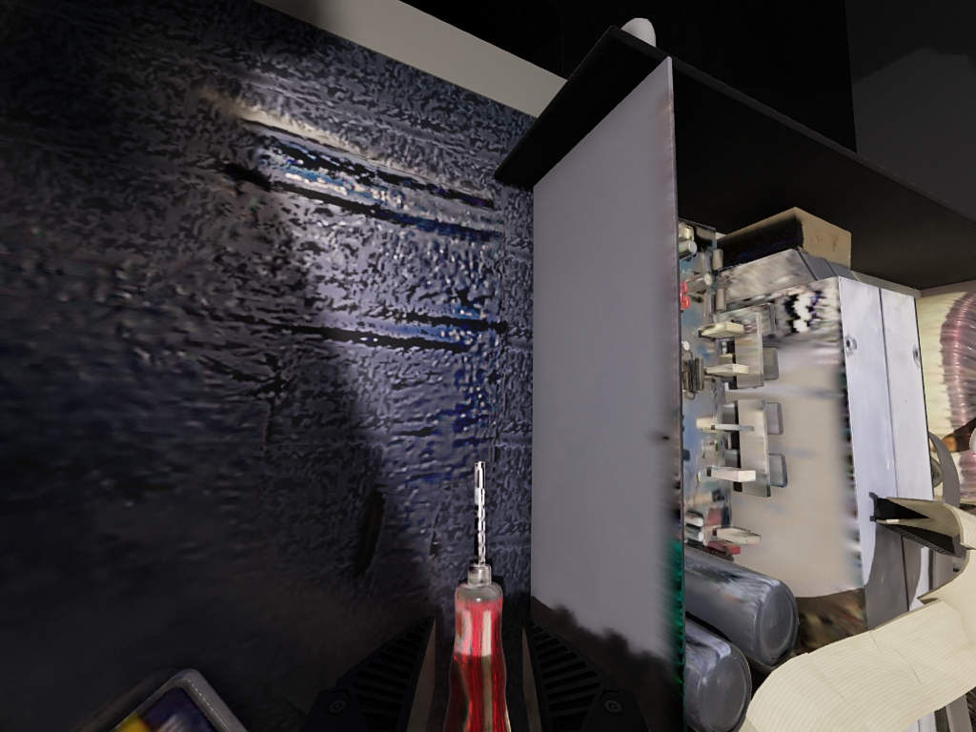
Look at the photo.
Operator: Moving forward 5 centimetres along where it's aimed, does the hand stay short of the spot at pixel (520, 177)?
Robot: No
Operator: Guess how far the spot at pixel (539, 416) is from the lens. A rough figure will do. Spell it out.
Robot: Nineteen centimetres
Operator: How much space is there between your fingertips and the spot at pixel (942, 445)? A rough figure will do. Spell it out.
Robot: Twenty-six centimetres
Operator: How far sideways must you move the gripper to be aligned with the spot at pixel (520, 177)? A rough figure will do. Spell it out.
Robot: Right by two centimetres
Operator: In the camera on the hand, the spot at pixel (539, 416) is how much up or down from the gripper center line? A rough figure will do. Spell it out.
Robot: Up by nine centimetres
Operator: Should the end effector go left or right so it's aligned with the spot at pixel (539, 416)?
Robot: Right
